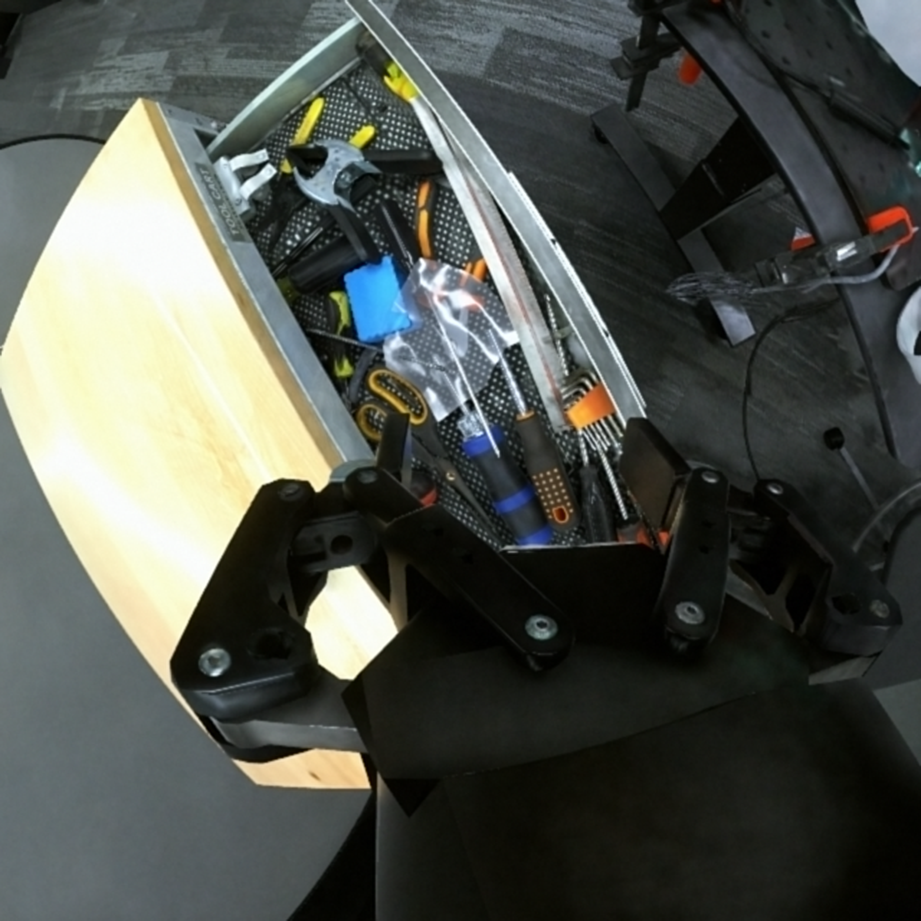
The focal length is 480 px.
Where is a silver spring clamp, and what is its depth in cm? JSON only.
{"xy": [337, 169], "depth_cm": 32.7}
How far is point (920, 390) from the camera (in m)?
0.251
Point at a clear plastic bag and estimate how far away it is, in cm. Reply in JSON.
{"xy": [474, 325], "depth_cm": 35.6}
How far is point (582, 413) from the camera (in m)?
0.362
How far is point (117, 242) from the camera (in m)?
0.308
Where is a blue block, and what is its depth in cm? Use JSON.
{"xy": [377, 318], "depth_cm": 36.3}
